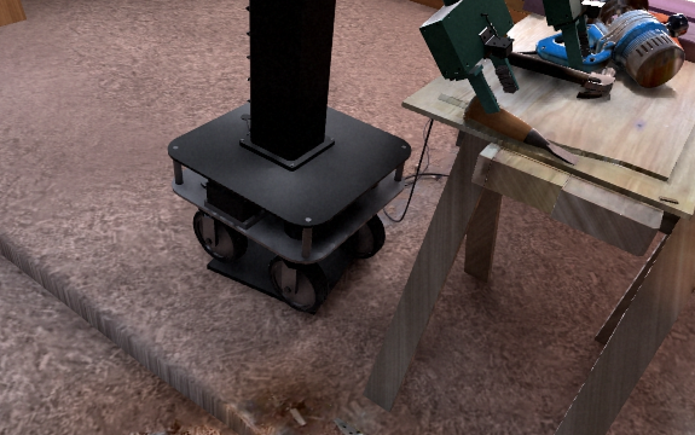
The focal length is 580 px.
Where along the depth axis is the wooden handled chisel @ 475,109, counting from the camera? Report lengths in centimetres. 96.0
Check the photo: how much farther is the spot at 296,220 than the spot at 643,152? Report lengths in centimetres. 27.6
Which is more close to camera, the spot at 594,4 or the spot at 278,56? spot at 594,4
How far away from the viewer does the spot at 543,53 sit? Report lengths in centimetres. 120.8
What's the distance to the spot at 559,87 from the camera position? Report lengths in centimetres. 112.1
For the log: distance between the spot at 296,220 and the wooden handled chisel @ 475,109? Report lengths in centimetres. 45.9
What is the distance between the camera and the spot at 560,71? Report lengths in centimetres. 112.8
